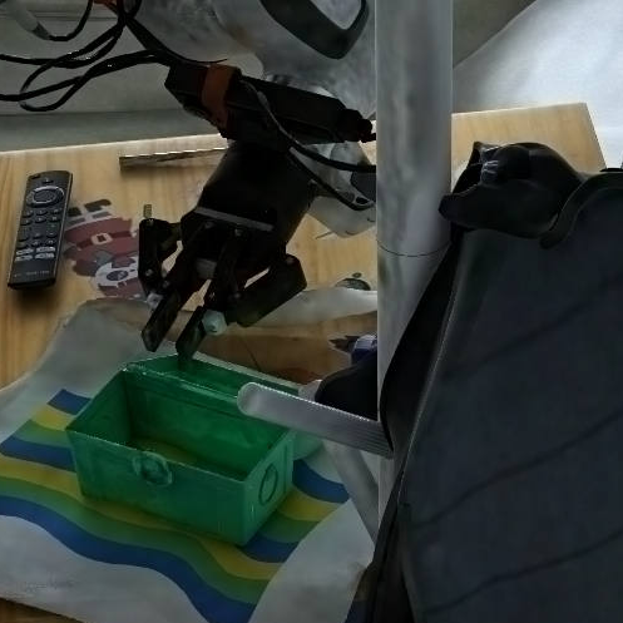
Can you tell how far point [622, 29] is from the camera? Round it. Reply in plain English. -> It's about 11 feet away.
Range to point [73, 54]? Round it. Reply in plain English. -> The camera is 7 feet from point [73, 54].
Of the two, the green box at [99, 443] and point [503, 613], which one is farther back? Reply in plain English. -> The green box at [99, 443] is deeper.
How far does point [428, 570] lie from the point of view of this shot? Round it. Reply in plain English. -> Maybe 5 feet.
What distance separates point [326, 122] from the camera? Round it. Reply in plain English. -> Roughly 7 feet from the viewpoint.
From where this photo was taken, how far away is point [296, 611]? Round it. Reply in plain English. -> Maybe 6 feet.
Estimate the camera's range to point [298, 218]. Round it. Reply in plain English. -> 7 feet, roughly.
